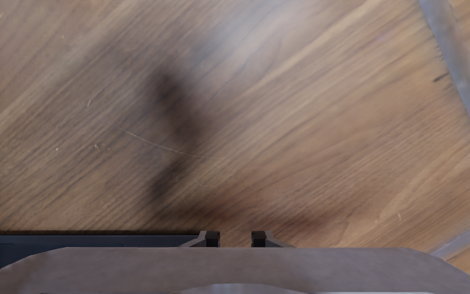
[request] If the gripper moves 8 centimetres in the direction it points, is it still short of the spot at [419, 198], or not?
[reply] Nope.
[request] Quick one: gripper-relative move to the spot at [435, 66], all three components (cm)? No need to be exact. Say it as you would aloud.
[reply] Right: sixteen centimetres, then up: fourteen centimetres, then forward: one centimetre.
[request] Gripper needs to face the spot at [419, 198]. What's the shift across and up/down (cm)? No need to be exact. Say it as you would aloud.
[reply] Right: seventeen centimetres, then up: two centimetres.
